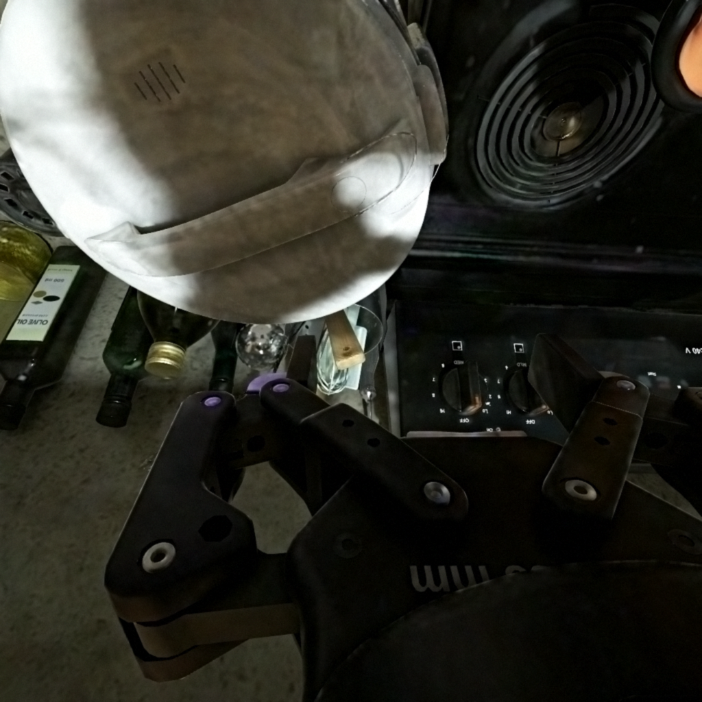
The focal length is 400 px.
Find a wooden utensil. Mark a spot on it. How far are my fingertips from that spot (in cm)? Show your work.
Where the fingertips would meet: at (418, 342), depth: about 17.2 cm
Wooden utensil: at (347, 350), depth: about 35.9 cm
Ahead = object depth - fingertip depth = 35.9 - 17.2 = 18.7 cm
Right of the fingertips: about -3.2 cm
Down from the fingertips: about 0.3 cm
Straight-line distance = sqrt(ahead^2 + right^2 + down^2) = sqrt(18.7^2 + (-3.2)^2 + 0.3^2) = 19.0 cm
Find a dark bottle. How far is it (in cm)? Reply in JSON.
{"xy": [69, 298], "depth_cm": 53.7}
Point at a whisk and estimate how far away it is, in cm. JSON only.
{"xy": [345, 373], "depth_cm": 47.4}
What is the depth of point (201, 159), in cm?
24.5
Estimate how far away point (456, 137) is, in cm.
43.4
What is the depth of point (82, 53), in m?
0.192
